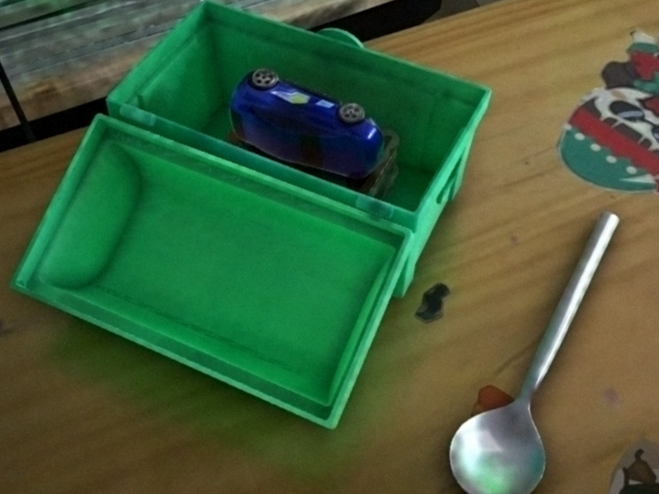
[request] i need the depth for the green lunch box at column 266, row 295
Say it as you would aloud.
[reply] thirty-seven centimetres
[request] Tell me if the point at column 484, row 170 is nearer to the camera than 20 centimetres. Yes or no?
[reply] no
[request] Let me know the depth of the silver spoon at column 512, row 444. Say it as you would aloud.
[reply] thirty-four centimetres
